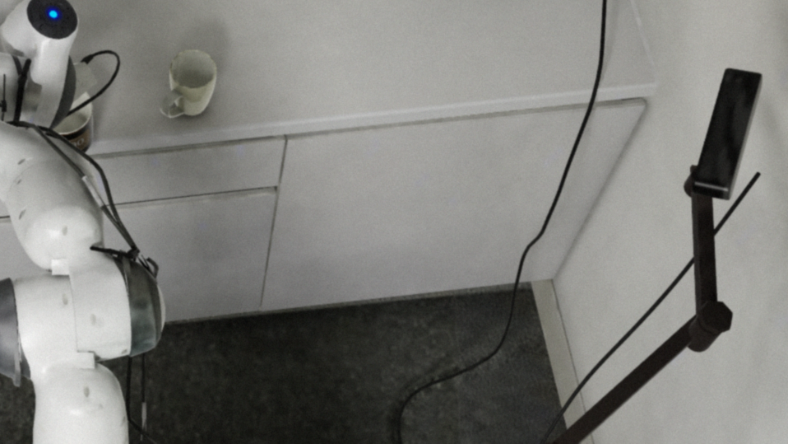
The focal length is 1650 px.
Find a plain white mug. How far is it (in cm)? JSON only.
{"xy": [197, 75], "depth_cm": 254.6}
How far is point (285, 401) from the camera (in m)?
3.289
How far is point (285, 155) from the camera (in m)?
2.662
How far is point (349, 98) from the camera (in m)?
2.591
